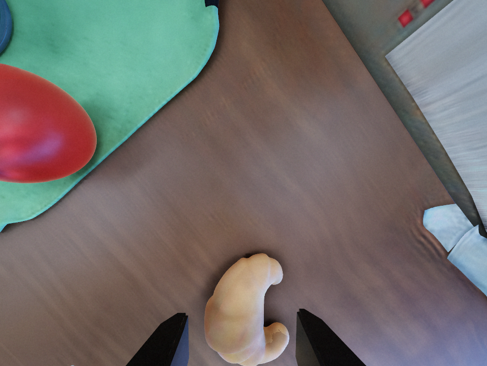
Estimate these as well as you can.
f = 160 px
- I need to line up with the white strip. How far sideways?
- 152mm to the right.
- How far must you still advance to be level with the spot at pixel [218, 128]?
- 23mm.
- how far is the white strip in front of gripper along the direction its pointing
- 24mm.
- wrist view, how much up or down to line the jaws with the white strip?
- 20mm up.
- Determine whether the spot at pixel [218, 128] is positioned to the right of the gripper in the frame. (yes/no)
- No.
